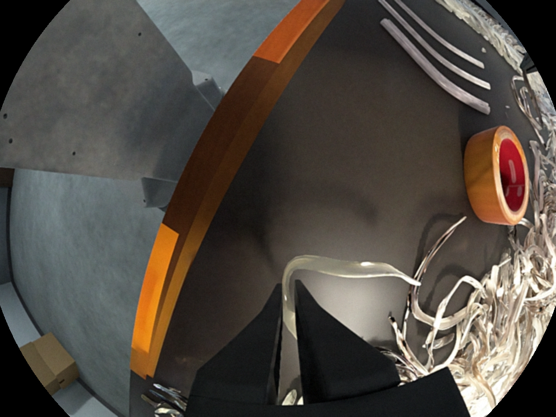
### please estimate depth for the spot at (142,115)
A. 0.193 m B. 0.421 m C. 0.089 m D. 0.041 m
A. 0.193 m

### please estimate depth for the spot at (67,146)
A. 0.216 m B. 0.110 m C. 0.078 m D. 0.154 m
B. 0.110 m

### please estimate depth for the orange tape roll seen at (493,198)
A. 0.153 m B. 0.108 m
B. 0.108 m

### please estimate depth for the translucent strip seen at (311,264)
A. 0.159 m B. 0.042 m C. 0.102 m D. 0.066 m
C. 0.102 m

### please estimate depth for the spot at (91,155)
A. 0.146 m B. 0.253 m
A. 0.146 m

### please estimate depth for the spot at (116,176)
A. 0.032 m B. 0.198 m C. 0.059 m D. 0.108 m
B. 0.198 m

